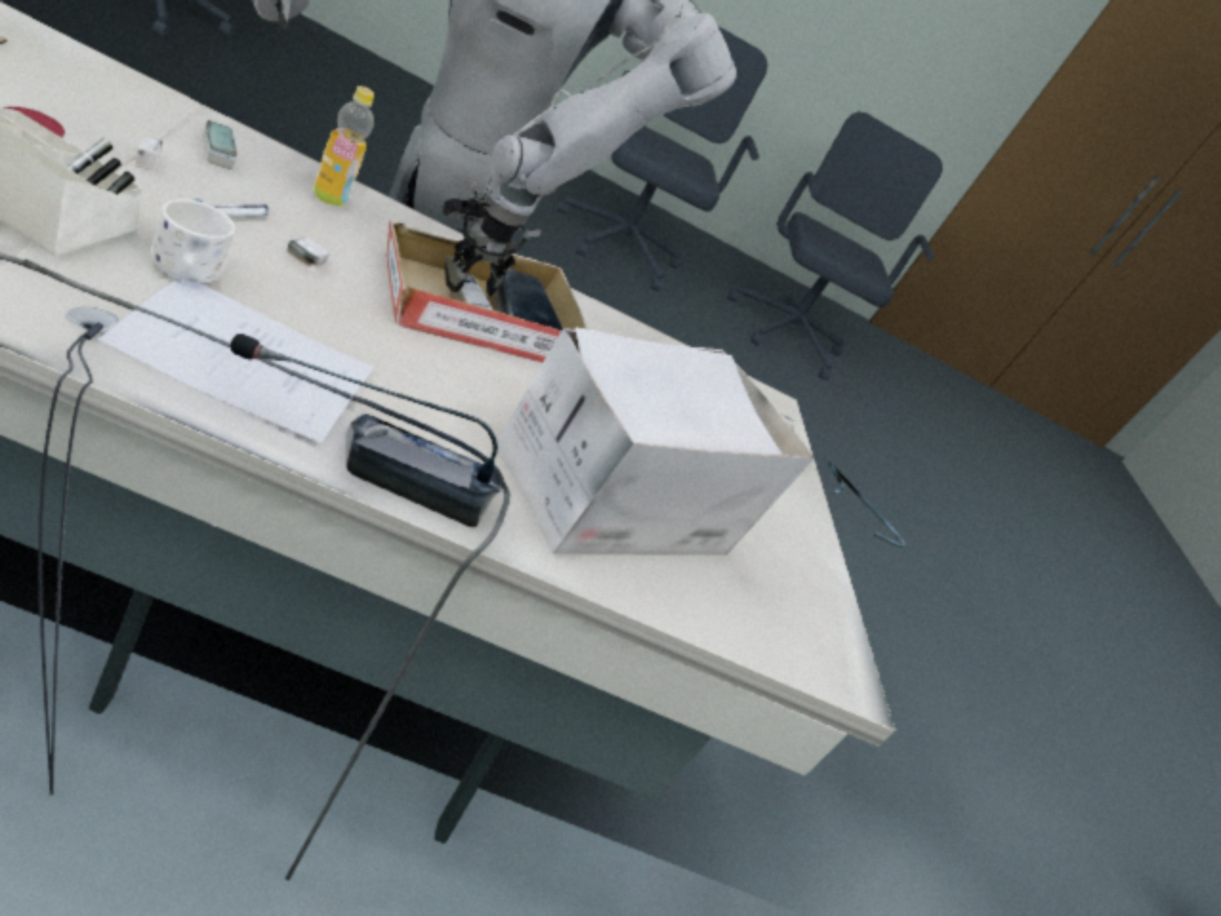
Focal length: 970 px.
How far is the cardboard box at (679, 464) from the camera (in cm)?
141.3
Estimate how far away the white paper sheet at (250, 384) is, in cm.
120.3
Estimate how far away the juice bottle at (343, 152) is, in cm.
173.7
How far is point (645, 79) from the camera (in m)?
1.50
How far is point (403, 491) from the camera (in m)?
1.25
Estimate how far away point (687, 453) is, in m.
1.25
